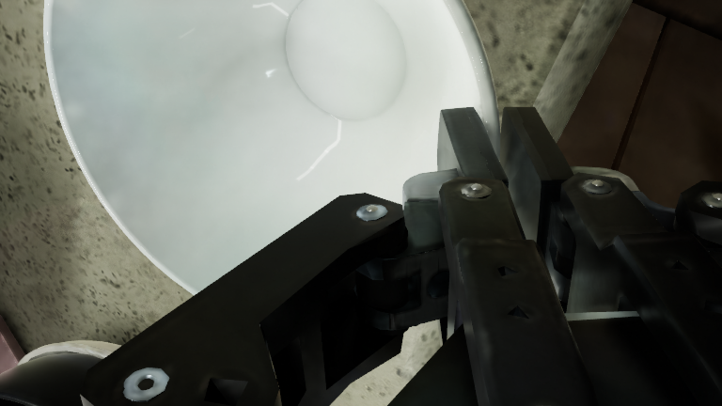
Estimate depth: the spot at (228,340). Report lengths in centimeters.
~9.4 cm.
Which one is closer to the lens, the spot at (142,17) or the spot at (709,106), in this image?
The spot at (142,17).
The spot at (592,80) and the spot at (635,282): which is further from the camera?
The spot at (592,80).
